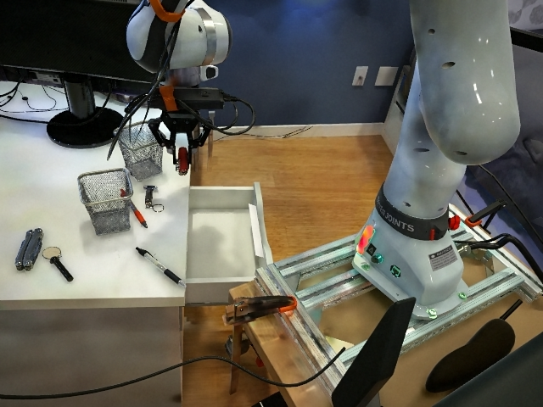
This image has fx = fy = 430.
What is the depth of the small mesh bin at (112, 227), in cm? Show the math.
Physical span ≈ 13.5 cm
Edge pixels: (101, 170), (113, 233)
Apparent span = √((113 − 101)² + (233 − 170)²) = 64 px
Distance from the camera = focal length × physical span / apparent span = 430 × 13.5 / 64 = 90.7 cm
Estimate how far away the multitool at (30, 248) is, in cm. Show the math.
Physical span ≈ 4.4 cm
Edge pixels: (19, 245), (40, 251)
Apparent span = √((40 − 19)² + (251 − 245)²) = 22 px
Distance from the camera = focal length × physical span / apparent span = 430 × 4.4 / 22 = 86.0 cm
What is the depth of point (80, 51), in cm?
101.8
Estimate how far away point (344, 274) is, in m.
0.798
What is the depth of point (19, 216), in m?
0.919
